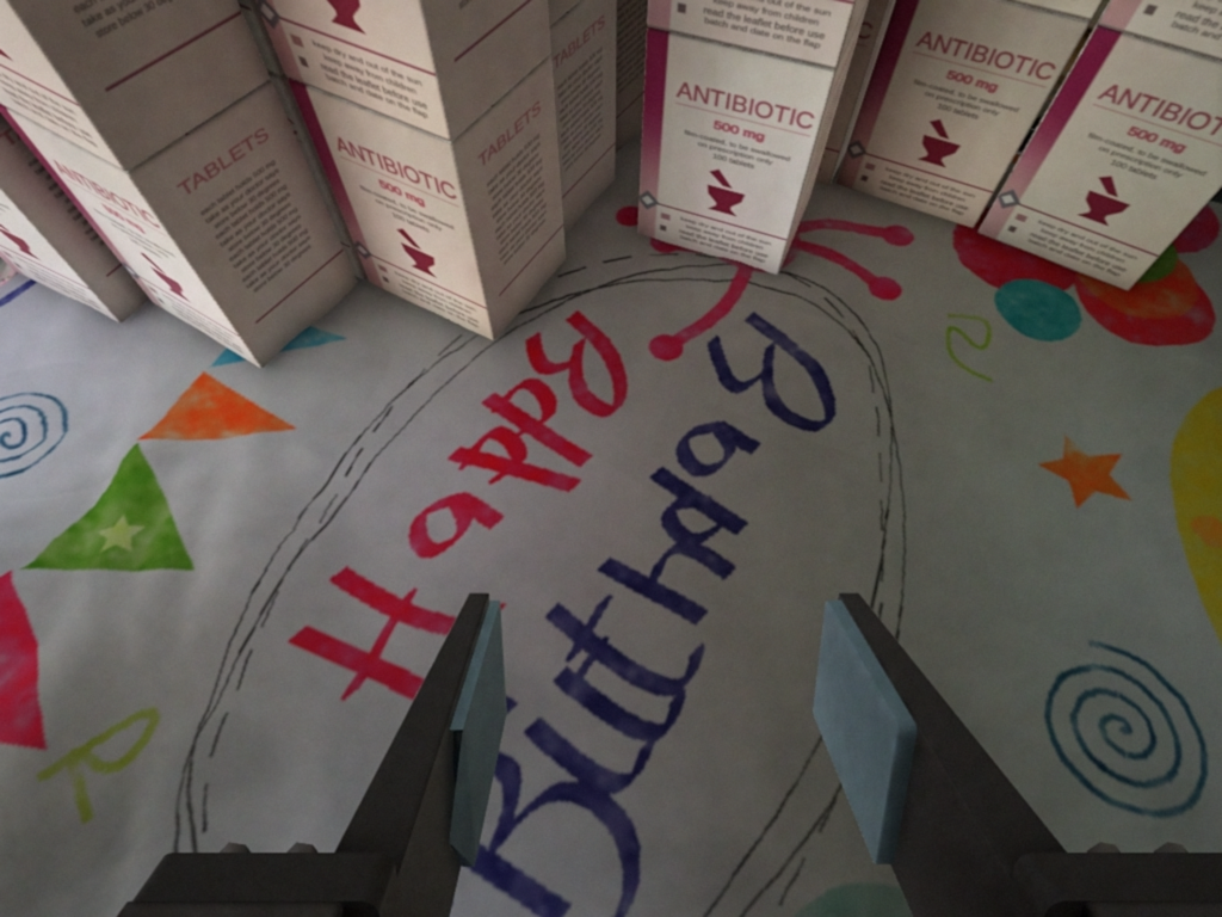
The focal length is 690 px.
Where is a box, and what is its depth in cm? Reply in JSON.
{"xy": [735, 155], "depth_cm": 27.4}
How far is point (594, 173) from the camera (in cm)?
32.6
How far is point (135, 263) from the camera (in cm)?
27.3
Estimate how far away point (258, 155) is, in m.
0.24
